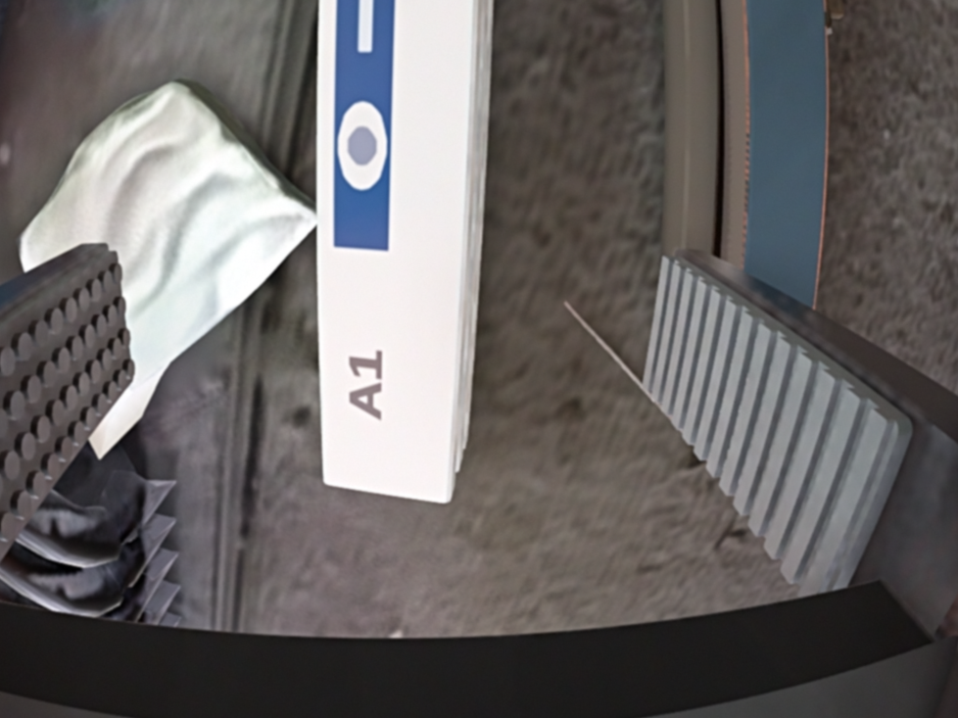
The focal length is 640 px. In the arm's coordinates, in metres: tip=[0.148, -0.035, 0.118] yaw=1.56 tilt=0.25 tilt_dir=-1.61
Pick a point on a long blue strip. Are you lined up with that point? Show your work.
Long blue strip: at (768, 144)
Going straight down, the gripper lands at: (425, 251)
Offset right in the picture ≈ 0.068 m
Offset up in the picture ≈ 0.029 m
Picture right, in the arm's axes = (cos(yaw), sin(yaw)) = (cos(1.56), sin(1.56)) = (0.011, 1.000)
Picture up, in the arm's axes = (-sin(yaw), cos(yaw)) = (-1.000, 0.011)
Move = offset right × picture right + offset up × picture up = 0.068 × (0.011, 1.000) + 0.029 × (-1.000, 0.011) = (-0.028, 0.068) m
New position = tip + move = (0.148, -0.035) + (-0.028, 0.068) = (0.120, 0.033) m
Length of the move = √((-0.028)² + 0.068²) = 0.074 m
Lined up (within 0.02 m)? 0.074 ≥ 0.02, so no
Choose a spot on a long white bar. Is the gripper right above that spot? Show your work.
Long white bar: at (398, 18)
Going straight down, the gripper lands at: (425, 251)
Offset right in the picture ≈ -0.007 m
Offset up in the picture ≈ 0.048 m
Picture right, in the arm's axes = (cos(yaw), sin(yaw)) = (cos(1.56), sin(1.56)) = (0.011, 1.000)
Picture up, in the arm's axes = (-sin(yaw), cos(yaw)) = (-1.000, 0.011)
Move = offset right × picture right + offset up × picture up = -0.007 × (0.011, 1.000) + 0.048 × (-1.000, 0.011) = (-0.048, -0.006) m
New position = tip + move = (0.148, -0.035) + (-0.048, -0.006) = (0.100, -0.041) m
Length of the move = √((-0.048)² + (-0.006)²) = 0.048 m
Lined up (within 0.02 m)? 0.048 ≥ 0.02, so no
